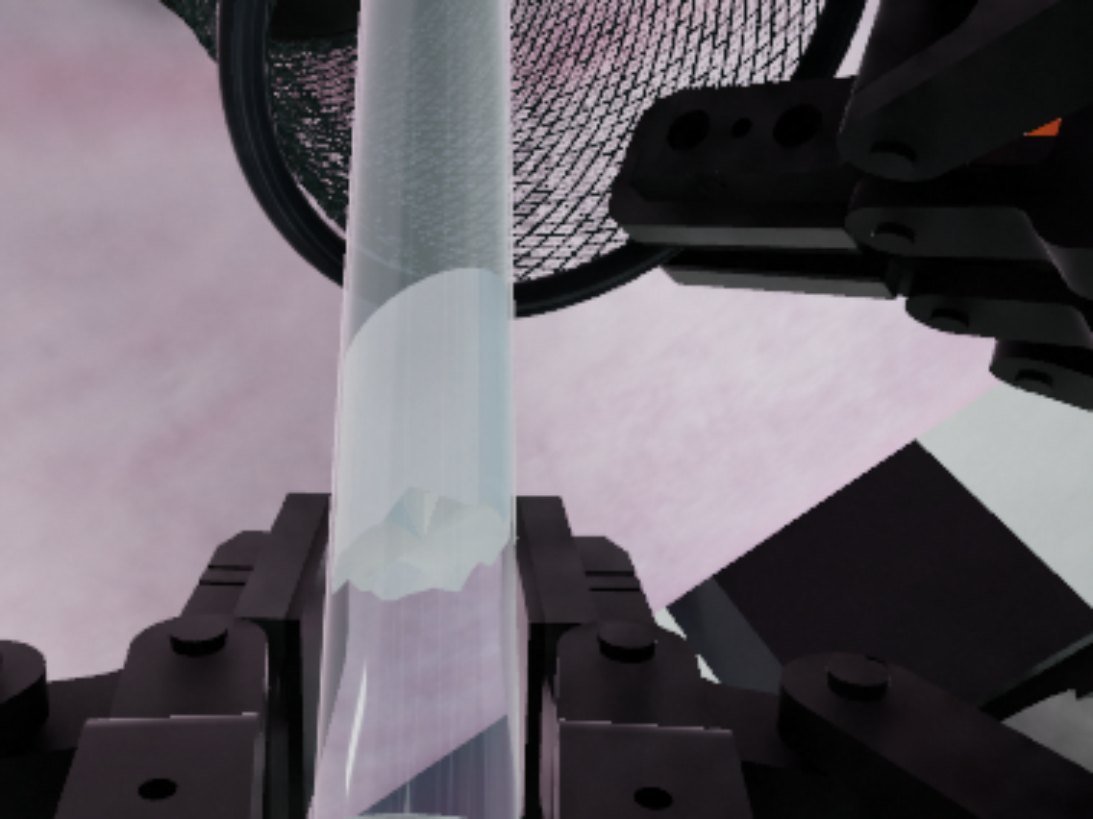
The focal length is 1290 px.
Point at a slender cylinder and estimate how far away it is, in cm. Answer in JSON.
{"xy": [399, 552], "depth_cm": 12.9}
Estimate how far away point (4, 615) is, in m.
0.317
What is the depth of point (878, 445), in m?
0.431
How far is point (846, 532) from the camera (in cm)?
68.3
